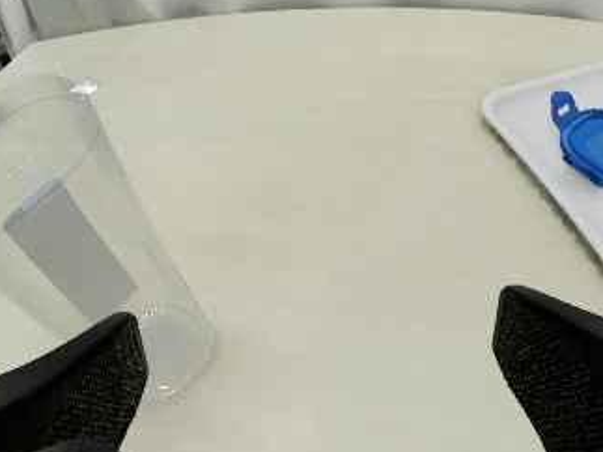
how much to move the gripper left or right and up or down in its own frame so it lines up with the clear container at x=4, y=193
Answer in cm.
Left by 9.0 centimetres / up by 3.6 centimetres.
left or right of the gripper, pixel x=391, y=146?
Right.
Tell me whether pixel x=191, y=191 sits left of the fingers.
Yep.
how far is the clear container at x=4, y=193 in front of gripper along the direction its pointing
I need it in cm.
0.7 centimetres.
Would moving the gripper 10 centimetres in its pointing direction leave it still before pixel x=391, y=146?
Yep.
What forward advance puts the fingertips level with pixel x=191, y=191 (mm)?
234 millimetres.
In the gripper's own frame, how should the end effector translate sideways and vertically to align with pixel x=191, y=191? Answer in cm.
Left by 8.4 centimetres / down by 1.9 centimetres.
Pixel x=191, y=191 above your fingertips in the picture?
Yep.
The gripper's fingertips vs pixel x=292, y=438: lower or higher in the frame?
Higher.
